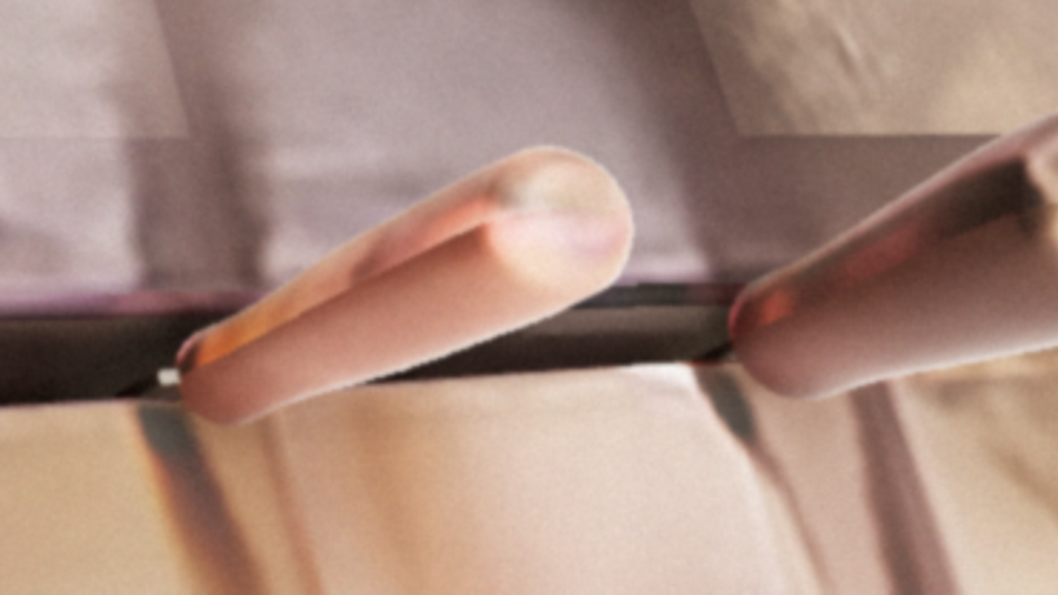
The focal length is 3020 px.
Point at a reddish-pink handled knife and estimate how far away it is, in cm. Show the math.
Position in the image: (476, 256)
Edges: (341, 246), (403, 370)
Span in the image = √((403 - 341)² + (370 - 246)²) = 139 px
Physical span ≈ 1.7 cm
Depth = focal length · physical span / span in the image = 3020 · 1.7 / 139 = 36.9 cm
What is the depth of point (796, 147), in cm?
47.8
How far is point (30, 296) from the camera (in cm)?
39.5
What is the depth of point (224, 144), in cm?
42.4
